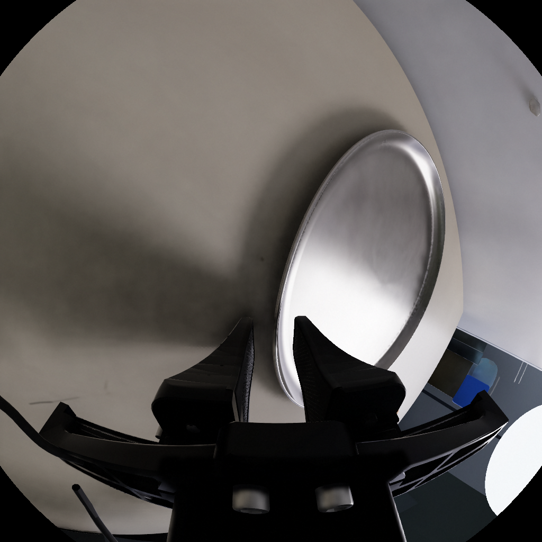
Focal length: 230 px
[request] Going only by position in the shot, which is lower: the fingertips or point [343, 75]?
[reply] The fingertips
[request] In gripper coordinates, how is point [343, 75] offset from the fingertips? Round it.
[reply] 5 centimeters to the right, then 15 centimeters up, then 3 centimeters forward
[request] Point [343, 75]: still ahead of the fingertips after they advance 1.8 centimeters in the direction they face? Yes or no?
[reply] Yes
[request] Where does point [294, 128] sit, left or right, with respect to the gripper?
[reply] Right
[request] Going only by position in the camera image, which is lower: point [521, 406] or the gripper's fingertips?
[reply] Point [521, 406]
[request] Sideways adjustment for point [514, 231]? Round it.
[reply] 37 centimeters to the right
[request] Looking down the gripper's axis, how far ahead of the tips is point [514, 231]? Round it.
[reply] ~10 centimeters
